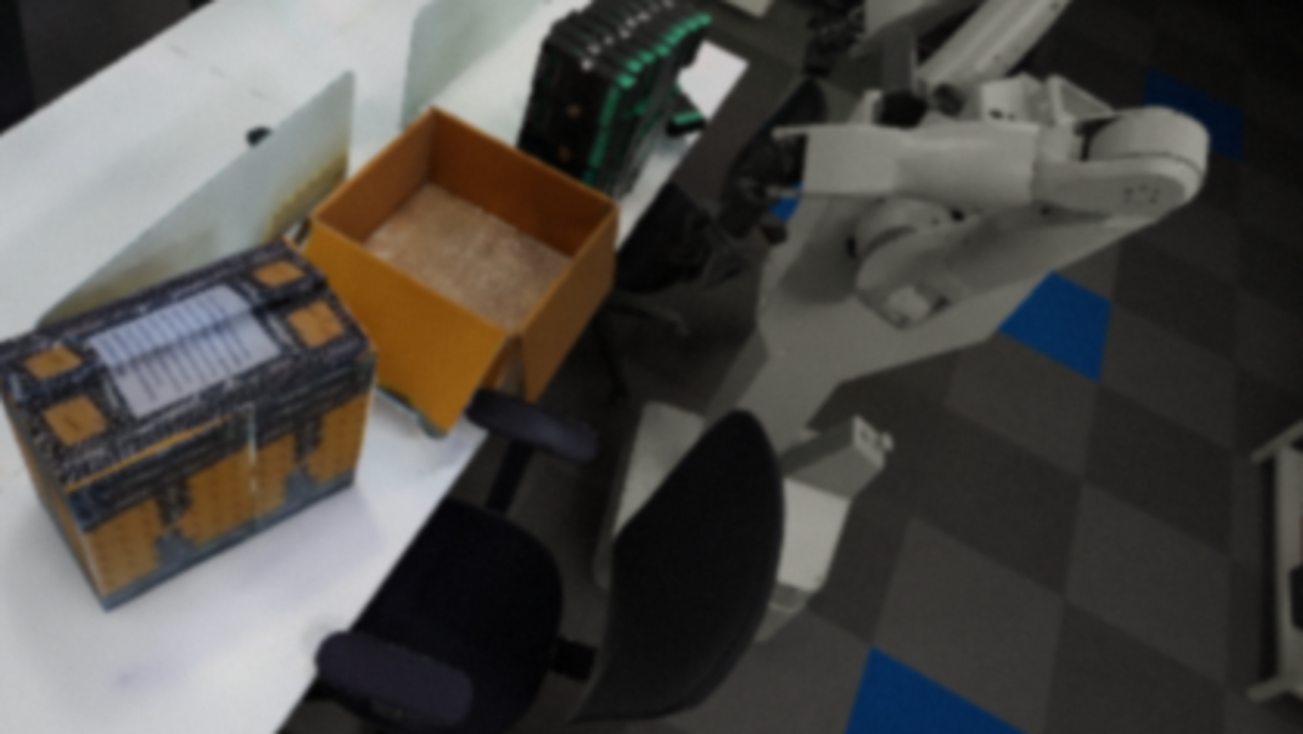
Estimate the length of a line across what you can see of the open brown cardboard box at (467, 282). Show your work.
True span ≈ 54.8 cm
Edges: (333, 193), (568, 349)
Span in pixels = sqrt((568 - 333)^2 + (349 - 193)^2) = 282 px
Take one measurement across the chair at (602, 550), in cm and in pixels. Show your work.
True span ≈ 77.4 cm
Edges: (314, 663), (783, 481)
Span in pixels = sqrt((783 - 314)^2 + (663 - 481)^2) = 503 px
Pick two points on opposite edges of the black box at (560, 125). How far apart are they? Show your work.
True span ≈ 18.6 cm
Edges: (529, 108), (605, 151)
Span in pixels = sqrt((605 - 529)^2 + (151 - 108)^2) = 87 px
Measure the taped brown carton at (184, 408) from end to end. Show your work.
True span ≈ 50.7 cm
Edges: (34, 486), (356, 320)
Span in pixels = sqrt((356 - 34)^2 + (486 - 320)^2) = 362 px
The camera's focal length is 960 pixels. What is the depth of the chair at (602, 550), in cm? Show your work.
Distance from the camera = focal length * true span / span in pixels = 960 * 77.4 / 503 = 147.7 cm
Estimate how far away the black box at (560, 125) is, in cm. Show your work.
Distance from the camera = focal length * true span / span in pixels = 960 * 18.6 / 87 = 205.2 cm
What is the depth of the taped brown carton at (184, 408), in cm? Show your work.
Distance from the camera = focal length * true span / span in pixels = 960 * 50.7 / 362 = 134.5 cm
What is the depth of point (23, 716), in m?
1.379
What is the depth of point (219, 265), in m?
1.422
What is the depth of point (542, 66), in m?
1.901
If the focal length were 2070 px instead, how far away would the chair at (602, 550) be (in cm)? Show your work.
Distance from the camera = focal length * true span / span in pixels = 2070 * 77.4 / 503 = 318.5 cm
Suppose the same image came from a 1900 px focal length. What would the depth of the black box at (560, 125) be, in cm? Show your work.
Distance from the camera = focal length * true span / span in pixels = 1900 * 18.6 / 87 = 406.2 cm
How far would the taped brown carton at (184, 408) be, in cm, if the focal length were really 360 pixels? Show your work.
Distance from the camera = focal length * true span / span in pixels = 360 * 50.7 / 362 = 50.4 cm
